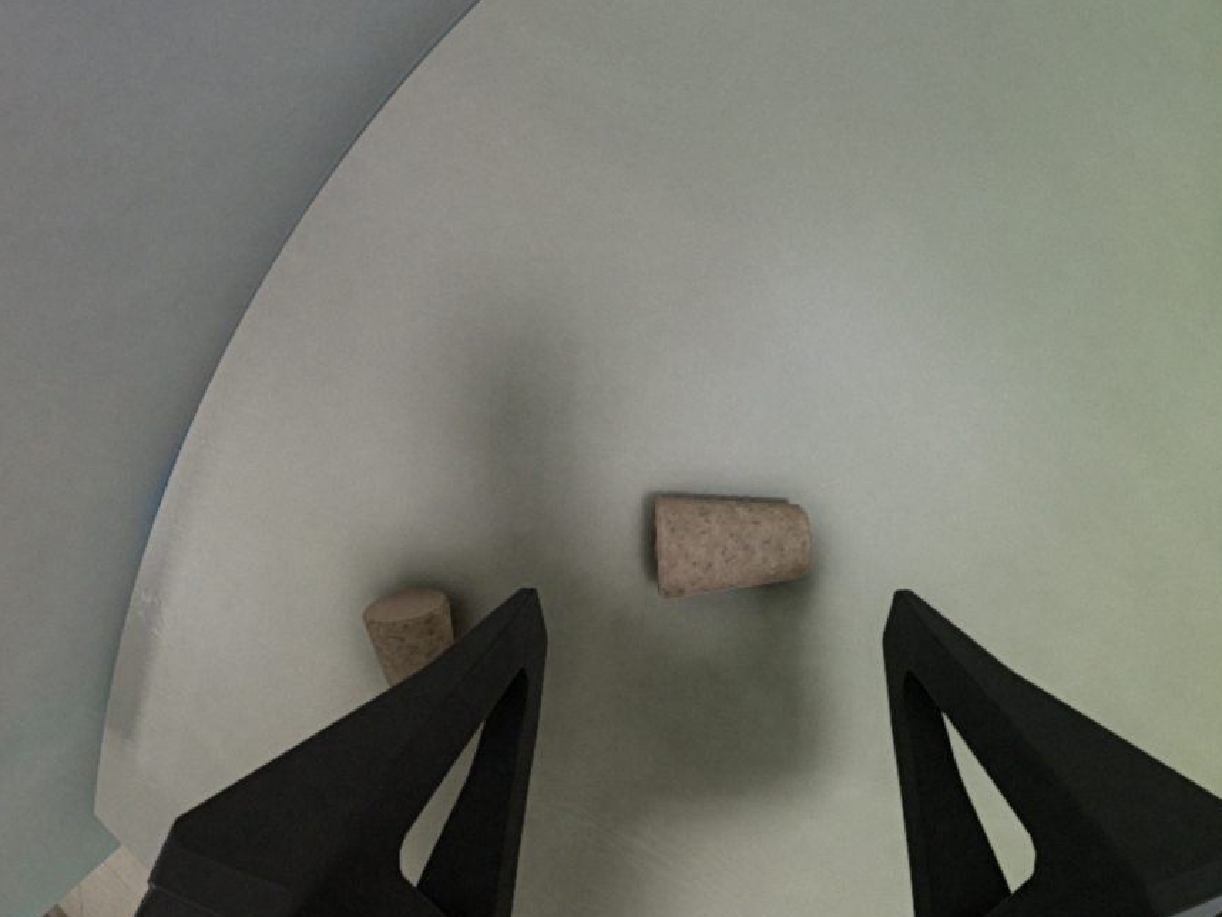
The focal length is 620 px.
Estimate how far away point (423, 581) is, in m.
0.150
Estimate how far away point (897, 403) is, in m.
0.143
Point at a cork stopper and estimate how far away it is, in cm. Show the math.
Position in the image: (768, 530)
Opposite edges: (655, 548), (811, 548)
Apparent span = 811 − 655 = 156 px
Physical span ≈ 3.4 cm
Depth = focal length × physical span ÷ apparent span = 620 × 3.4 ÷ 156 = 13.5 cm
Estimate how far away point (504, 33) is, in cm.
12.7
